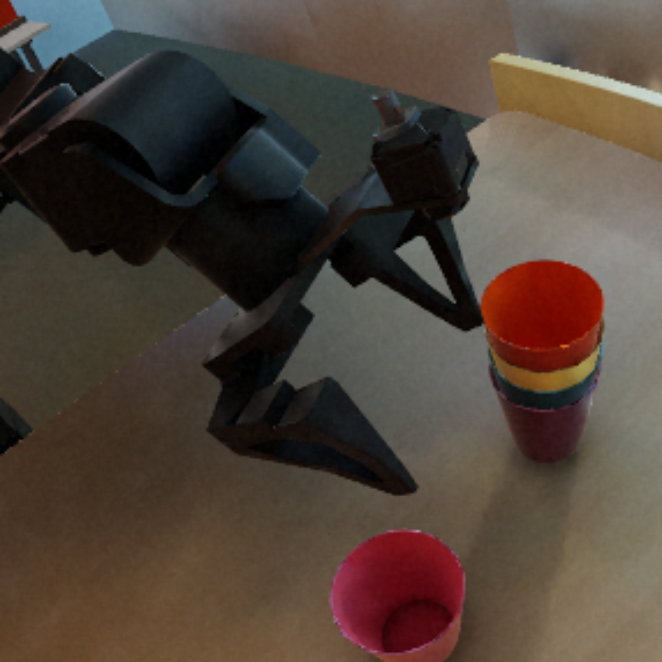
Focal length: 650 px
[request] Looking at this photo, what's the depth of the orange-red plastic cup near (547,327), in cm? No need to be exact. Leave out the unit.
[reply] 43
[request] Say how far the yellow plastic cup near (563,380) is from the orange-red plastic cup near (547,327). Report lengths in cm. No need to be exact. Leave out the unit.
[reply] 7
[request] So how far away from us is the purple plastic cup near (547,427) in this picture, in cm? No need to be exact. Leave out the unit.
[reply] 41
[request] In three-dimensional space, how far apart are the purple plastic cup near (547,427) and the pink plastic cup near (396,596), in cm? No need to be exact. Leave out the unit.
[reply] 15
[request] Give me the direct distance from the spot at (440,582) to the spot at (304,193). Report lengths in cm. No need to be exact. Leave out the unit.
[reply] 26
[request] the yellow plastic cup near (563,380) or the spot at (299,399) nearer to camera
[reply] spot at (299,399)
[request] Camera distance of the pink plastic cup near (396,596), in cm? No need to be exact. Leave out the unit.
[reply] 40
